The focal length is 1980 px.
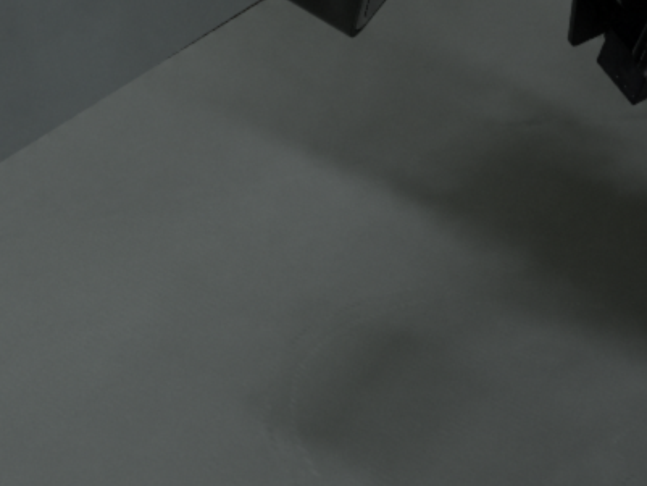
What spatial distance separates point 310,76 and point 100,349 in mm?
148

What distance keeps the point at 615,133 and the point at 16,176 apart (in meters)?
0.20

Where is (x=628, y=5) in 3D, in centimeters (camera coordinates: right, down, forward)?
(7.8, -6.0, 50.4)

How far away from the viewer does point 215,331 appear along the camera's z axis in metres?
0.59

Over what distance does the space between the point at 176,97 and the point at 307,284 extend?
12.8 cm

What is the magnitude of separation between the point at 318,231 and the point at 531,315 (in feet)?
0.28

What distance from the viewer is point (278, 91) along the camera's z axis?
0.69 metres

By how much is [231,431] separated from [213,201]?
0.11 meters

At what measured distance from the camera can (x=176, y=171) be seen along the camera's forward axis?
661 millimetres

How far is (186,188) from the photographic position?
652mm

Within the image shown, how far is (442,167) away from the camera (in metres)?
0.63

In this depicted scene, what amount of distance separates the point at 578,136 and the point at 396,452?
148mm

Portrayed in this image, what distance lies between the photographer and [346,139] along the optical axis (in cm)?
65.7

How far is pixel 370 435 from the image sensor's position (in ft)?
1.77

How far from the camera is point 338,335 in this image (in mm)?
576

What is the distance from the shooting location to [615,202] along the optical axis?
0.60 meters

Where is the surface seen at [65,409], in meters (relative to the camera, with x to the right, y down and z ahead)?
(-0.075, 0.048, 0.574)

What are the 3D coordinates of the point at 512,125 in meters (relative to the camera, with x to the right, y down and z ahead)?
(0.061, -0.038, 0.644)
